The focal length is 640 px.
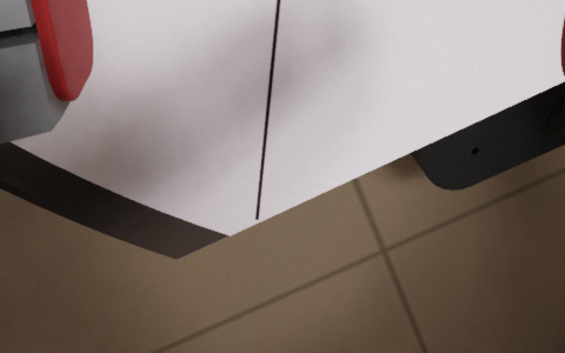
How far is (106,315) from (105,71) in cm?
107.5

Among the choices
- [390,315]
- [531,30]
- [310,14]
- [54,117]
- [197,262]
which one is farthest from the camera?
[390,315]

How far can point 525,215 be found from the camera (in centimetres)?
134.6

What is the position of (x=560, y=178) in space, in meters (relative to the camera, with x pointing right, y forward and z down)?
(0.587, 1.312, 0.004)

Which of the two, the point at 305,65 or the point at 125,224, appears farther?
the point at 125,224

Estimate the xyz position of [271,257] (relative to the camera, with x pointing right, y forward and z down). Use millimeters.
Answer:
(-22, 1286, 161)

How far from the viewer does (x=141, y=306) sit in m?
1.29

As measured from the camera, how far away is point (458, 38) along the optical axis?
318mm

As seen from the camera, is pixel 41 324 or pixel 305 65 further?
pixel 41 324

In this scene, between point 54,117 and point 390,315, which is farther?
point 390,315

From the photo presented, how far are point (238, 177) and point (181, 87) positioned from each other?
5.6 centimetres

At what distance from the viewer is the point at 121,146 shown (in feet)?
1.04

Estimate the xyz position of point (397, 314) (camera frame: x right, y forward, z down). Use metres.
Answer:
(0.258, 1.423, 0.311)

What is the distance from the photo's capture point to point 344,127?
0.33 metres

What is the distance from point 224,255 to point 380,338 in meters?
0.44

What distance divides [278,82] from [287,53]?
0.01 meters

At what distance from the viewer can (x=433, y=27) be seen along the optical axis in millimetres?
313

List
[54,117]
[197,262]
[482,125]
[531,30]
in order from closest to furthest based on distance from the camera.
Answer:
[54,117], [531,30], [482,125], [197,262]

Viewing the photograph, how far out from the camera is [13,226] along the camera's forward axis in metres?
1.16

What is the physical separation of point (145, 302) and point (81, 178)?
1.01 m

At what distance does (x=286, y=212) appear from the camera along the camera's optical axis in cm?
124.0

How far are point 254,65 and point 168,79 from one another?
4.1 cm

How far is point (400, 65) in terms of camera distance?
1.049 feet
